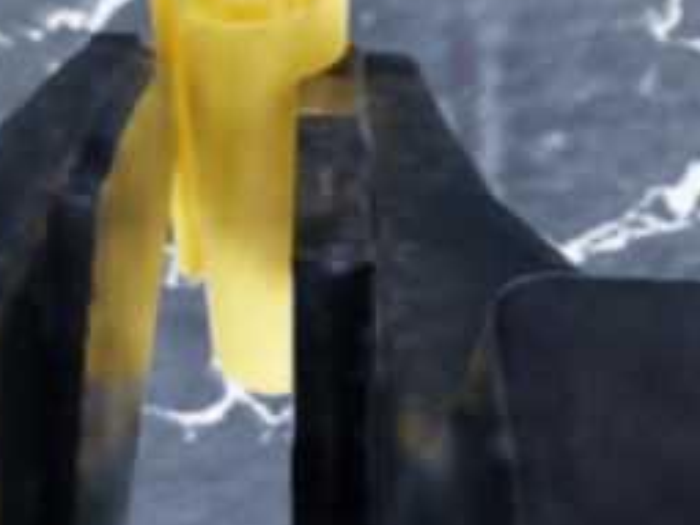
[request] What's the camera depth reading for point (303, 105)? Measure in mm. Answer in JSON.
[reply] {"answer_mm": 127}
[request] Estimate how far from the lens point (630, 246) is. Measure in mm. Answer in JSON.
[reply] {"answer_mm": 222}
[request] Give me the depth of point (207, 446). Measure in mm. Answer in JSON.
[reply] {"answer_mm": 244}
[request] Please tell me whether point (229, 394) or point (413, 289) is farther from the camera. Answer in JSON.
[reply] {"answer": "point (229, 394)"}
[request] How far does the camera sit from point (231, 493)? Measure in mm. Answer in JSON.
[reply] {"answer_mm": 252}
